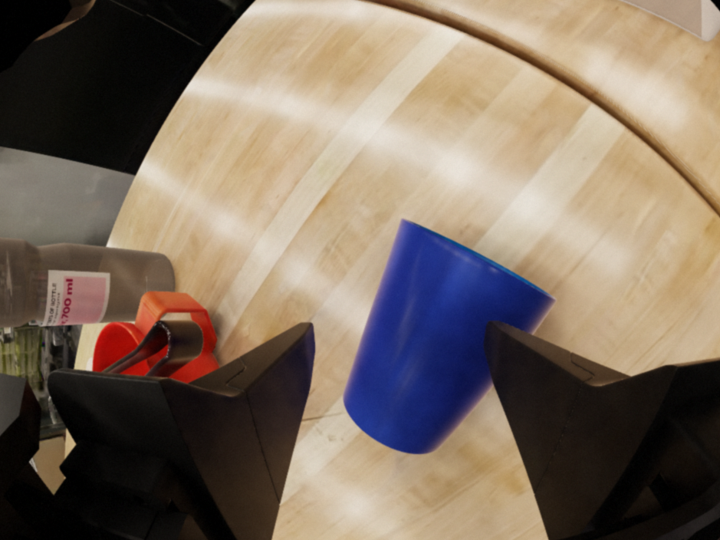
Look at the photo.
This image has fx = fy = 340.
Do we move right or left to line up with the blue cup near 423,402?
right
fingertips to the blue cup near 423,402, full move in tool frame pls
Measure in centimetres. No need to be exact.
right by 1 / down by 4 / forward by 1
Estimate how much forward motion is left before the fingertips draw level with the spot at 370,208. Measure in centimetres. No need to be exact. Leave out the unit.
13
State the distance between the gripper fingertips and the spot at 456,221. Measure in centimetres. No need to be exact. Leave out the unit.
11
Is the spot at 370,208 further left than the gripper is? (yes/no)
Yes.
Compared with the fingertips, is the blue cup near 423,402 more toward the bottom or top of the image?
Bottom.
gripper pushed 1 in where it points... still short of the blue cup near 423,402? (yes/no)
No.
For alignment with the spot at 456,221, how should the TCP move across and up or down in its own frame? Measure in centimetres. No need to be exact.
right by 4 / up by 2
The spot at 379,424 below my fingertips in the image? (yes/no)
Yes.
